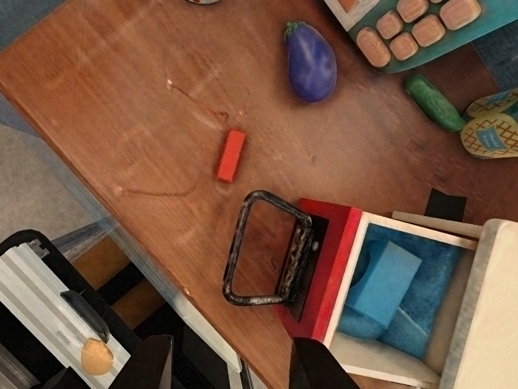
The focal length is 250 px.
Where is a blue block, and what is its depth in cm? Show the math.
Position in the image: (388, 263)
Endpoints: (362, 315), (398, 245)
Size in the image = √((398 − 362)² + (315 − 245)²) = 79 px
Physical size ≈ 6.0 cm
Depth = focal length × physical size ÷ size in the image = 250 × 6.0 ÷ 79 = 19.0 cm
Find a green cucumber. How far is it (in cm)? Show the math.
Position in the image: (446, 111)
Endpoints: (408, 77), (457, 130)
Size in the image = √((457 − 408)² + (130 − 77)²) = 72 px
Physical size ≈ 7.5 cm
Depth = focal length × physical size ÷ size in the image = 250 × 7.5 ÷ 72 = 26.0 cm
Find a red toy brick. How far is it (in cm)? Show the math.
Position in the image: (228, 160)
Endpoints: (223, 179), (237, 131)
Size in the image = √((237 − 223)² + (179 − 131)²) = 50 px
Physical size ≈ 4.7 cm
Depth = focal length × physical size ÷ size in the image = 250 × 4.7 ÷ 50 = 23.5 cm
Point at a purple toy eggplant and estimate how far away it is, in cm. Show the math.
Position in the image: (305, 41)
Endpoints: (307, 24), (315, 102)
Size in the image = √((315 − 307)² + (102 − 24)²) = 78 px
Physical size ≈ 6.8 cm
Depth = focal length × physical size ÷ size in the image = 250 × 6.8 ÷ 78 = 21.8 cm
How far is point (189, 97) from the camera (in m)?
0.238
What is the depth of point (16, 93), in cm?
22.3
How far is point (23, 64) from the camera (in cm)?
22.2
